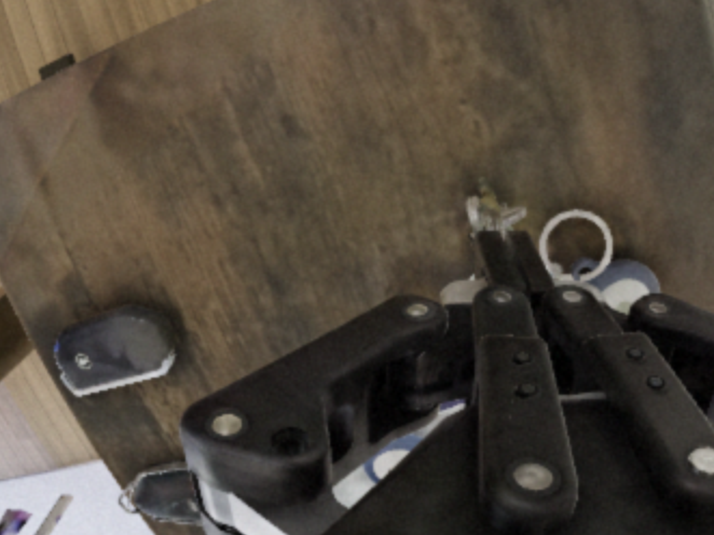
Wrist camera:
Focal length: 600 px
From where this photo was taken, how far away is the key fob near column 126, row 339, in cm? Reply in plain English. The depth of the key fob near column 126, row 339 is 26.5 cm.
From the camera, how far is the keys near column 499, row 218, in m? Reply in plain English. The keys near column 499, row 218 appears at a camera distance of 0.167 m.
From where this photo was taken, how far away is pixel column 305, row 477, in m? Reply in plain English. The distance between the lens and pixel column 305, row 477 is 0.082 m.
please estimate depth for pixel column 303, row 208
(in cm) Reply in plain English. The depth of pixel column 303, row 208 is 24.5 cm.
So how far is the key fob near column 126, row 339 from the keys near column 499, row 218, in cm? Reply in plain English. Taking depth into account, the key fob near column 126, row 339 and the keys near column 499, row 218 are 18.3 cm apart.
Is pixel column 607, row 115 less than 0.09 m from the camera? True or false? false
